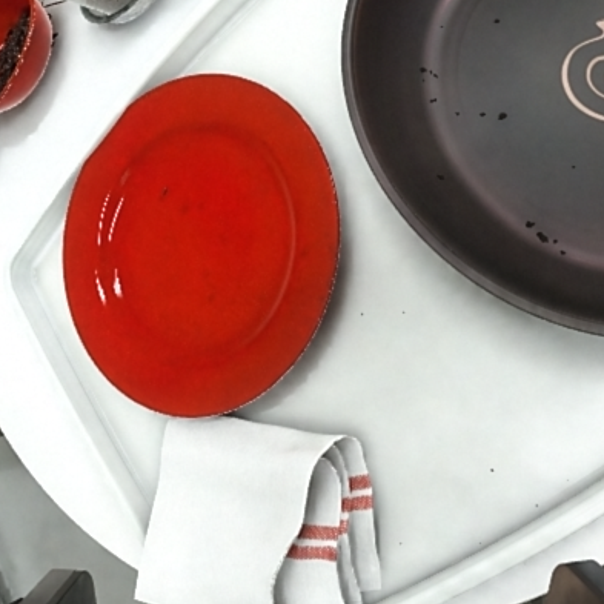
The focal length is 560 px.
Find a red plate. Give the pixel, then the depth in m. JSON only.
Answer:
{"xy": [231, 275], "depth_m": 0.401}

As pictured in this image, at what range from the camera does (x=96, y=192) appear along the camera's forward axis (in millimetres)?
447

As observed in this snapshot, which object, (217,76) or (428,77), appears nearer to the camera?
(428,77)

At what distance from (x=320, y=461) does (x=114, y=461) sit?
199mm

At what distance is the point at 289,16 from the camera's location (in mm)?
385

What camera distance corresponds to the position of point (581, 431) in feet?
0.97

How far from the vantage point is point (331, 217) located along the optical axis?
0.34 meters

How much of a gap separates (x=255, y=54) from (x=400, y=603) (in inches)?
15.86

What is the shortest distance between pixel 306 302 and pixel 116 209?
201 mm

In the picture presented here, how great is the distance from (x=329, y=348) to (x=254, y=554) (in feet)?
0.49

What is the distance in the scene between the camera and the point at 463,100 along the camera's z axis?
0.33 m

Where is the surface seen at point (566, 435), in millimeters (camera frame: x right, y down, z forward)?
(159, 76, 300)

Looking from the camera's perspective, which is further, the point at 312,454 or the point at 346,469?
the point at 346,469

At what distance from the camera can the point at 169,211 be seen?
16.80 inches

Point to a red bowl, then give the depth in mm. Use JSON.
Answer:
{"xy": [5, 0], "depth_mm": 500}

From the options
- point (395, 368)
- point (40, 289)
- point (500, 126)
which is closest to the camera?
point (500, 126)

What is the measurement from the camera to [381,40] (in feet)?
1.06

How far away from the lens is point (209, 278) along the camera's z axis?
0.41 m

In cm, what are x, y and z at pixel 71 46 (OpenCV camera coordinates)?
(-23.0, -26.8, 50.0)
